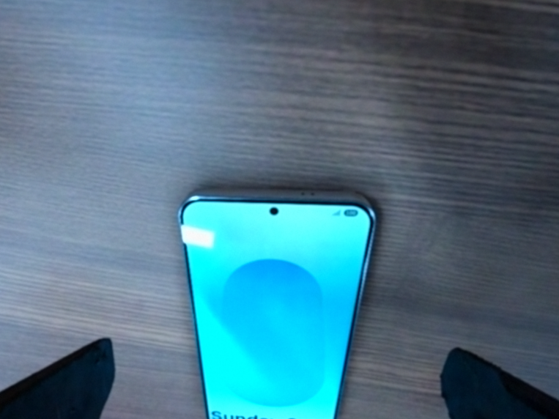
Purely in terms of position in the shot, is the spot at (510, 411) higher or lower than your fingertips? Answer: Lower
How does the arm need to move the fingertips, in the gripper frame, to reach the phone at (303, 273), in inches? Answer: right 0.5, up 0.4, forward 1.3
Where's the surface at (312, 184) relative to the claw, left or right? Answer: right
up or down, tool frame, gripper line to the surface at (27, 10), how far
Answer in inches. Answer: up 3.9
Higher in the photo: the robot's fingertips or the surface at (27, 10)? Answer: The surface at (27, 10)
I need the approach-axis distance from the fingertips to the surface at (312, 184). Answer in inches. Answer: 1.4
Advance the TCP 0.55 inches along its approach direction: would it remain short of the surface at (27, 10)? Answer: Yes
